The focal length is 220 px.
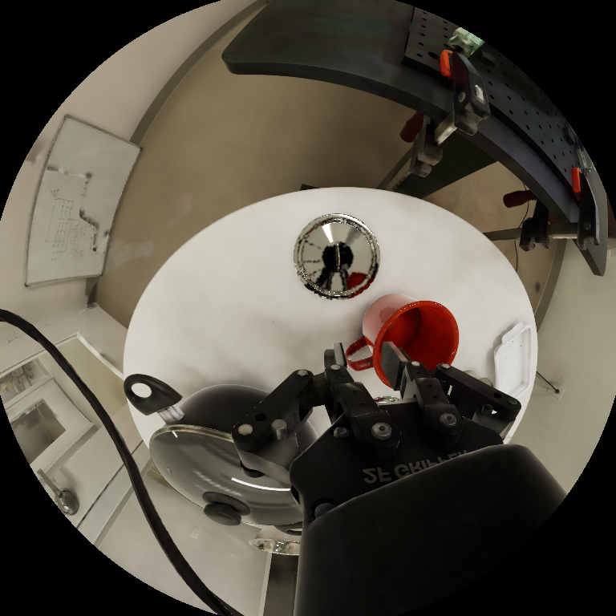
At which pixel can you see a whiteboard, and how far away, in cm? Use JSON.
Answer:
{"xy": [77, 239], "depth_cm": 69.6}

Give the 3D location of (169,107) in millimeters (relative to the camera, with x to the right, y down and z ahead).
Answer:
(-837, -1210, 743)

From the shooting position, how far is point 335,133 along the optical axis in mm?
804

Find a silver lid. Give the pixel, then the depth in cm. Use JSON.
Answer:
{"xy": [347, 246], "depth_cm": 23.8}

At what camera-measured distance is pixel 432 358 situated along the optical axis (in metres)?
0.21

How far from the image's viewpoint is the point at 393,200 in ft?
0.74

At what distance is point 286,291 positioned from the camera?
256mm

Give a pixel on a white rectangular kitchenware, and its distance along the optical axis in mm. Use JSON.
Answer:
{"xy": [515, 373], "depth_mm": 272}

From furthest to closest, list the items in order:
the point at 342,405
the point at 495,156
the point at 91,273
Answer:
the point at 91,273 > the point at 495,156 > the point at 342,405

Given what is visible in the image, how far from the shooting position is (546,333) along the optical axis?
0.81 metres

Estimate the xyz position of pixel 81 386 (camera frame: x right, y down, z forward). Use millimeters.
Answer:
(-104, 36, 58)

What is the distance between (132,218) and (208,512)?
1398 millimetres

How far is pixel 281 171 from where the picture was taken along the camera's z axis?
0.86 metres

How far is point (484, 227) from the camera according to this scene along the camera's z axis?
869 millimetres

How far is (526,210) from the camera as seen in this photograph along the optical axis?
80.8cm

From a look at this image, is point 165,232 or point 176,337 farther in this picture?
point 165,232

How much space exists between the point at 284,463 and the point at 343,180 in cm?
102.8

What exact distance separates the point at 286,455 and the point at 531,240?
0.35 m

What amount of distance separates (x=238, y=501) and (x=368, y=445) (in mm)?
239

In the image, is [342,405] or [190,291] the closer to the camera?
[342,405]
